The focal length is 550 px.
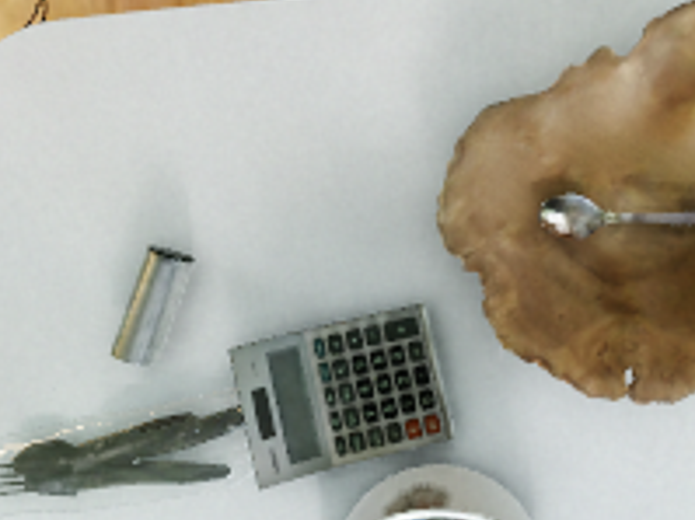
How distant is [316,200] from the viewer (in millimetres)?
430

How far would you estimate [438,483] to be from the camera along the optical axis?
367mm

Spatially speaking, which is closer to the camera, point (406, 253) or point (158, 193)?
point (406, 253)

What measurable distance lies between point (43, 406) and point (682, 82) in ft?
1.724

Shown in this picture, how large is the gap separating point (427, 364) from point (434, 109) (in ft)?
0.629

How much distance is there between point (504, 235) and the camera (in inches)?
14.86

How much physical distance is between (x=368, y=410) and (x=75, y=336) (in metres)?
0.230

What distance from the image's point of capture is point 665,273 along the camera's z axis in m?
0.363

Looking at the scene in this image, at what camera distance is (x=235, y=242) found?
441 millimetres

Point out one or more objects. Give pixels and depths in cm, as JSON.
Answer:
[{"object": "grey calculator", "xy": [347, 406], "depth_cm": 40.9}, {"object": "silver cylinder", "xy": [155, 273], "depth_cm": 41.7}, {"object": "silver spoon", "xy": [578, 211], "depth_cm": 38.1}, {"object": "grey plastic cutlery", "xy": [85, 451], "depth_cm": 44.2}]

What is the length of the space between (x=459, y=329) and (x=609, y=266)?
120 millimetres

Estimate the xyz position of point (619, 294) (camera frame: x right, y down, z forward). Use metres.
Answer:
(0.198, 0.025, 0.367)

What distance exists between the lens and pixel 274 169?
436mm

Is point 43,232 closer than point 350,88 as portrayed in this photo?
No

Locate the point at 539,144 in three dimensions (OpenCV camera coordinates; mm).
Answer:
(141, -82, 375)

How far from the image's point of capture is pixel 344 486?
1.396 feet

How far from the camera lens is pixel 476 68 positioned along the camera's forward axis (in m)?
0.408
